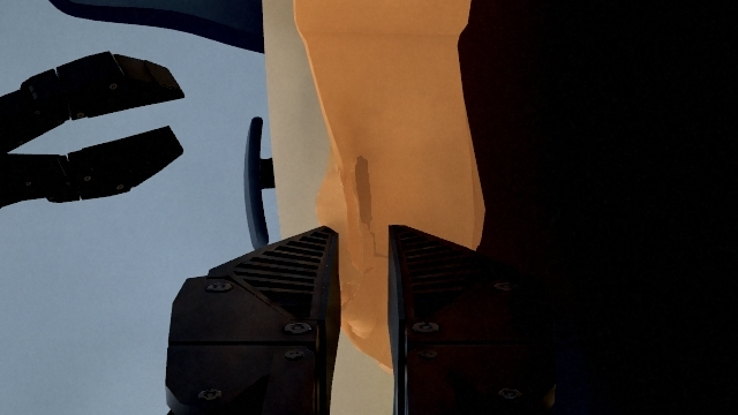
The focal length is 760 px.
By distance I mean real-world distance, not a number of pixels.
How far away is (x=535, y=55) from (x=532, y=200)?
41mm

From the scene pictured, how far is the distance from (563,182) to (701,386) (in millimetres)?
68

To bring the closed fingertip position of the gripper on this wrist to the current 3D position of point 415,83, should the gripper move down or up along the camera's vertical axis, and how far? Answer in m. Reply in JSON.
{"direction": "up", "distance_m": 0.050}

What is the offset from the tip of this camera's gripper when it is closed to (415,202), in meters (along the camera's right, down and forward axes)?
(0.013, -0.019, 0.003)

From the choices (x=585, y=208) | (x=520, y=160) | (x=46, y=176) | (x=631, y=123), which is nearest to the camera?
(x=631, y=123)

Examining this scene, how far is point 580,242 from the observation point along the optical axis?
0.198 metres

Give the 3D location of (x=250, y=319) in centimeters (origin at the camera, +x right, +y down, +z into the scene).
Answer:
(-2.1, 2.0, 13.3)

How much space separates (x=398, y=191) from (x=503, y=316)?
0.235ft

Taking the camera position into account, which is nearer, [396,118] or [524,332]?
[524,332]

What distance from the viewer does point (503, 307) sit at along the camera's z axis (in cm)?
13.9

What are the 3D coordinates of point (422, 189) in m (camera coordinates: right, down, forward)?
(0.014, -0.005, 0.200)

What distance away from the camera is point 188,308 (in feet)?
0.456

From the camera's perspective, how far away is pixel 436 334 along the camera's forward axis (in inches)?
4.98

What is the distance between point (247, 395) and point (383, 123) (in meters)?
0.104

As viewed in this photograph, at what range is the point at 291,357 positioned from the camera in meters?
0.115

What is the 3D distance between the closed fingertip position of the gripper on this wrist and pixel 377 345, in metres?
0.031

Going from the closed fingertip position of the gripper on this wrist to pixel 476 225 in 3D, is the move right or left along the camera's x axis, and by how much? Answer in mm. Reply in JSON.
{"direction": "right", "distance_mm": 31}

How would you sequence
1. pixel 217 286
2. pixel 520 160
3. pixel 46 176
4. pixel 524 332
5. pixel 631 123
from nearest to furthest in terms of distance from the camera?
1. pixel 524 332
2. pixel 217 286
3. pixel 631 123
4. pixel 520 160
5. pixel 46 176

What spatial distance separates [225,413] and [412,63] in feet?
0.381

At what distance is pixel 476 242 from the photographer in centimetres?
21.2

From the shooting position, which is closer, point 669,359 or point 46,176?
point 669,359

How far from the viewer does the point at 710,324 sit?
15.2 cm

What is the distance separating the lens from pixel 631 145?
0.569 feet

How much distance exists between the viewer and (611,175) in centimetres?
18.2

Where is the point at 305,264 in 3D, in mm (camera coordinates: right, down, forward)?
(-14, 12, 164)

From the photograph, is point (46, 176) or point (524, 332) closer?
point (524, 332)

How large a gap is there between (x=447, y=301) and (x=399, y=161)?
0.204 ft
